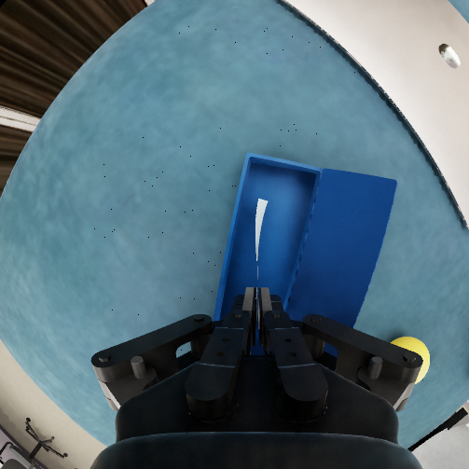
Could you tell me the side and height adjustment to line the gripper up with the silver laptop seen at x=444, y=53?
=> Right by 188 millimetres, up by 229 millimetres
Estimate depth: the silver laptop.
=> 144 millimetres
